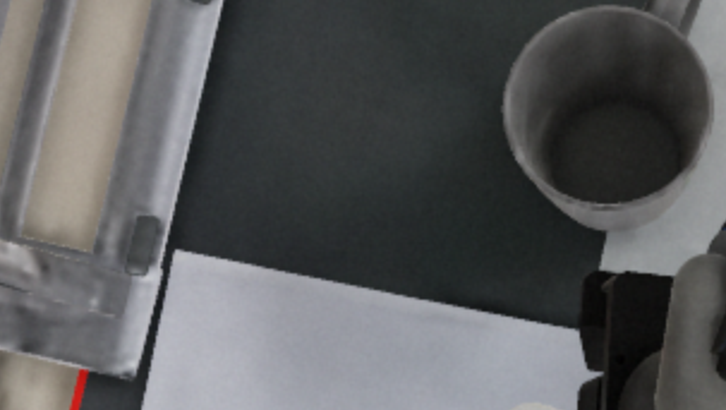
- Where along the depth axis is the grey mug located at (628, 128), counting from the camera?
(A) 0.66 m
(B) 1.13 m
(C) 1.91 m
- C
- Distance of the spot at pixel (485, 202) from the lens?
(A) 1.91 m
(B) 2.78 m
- A
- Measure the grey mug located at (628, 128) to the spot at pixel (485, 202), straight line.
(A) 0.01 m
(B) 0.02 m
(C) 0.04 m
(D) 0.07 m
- D
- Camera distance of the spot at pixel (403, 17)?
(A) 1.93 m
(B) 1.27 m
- A
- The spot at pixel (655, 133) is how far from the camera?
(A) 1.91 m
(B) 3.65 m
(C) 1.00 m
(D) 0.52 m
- A
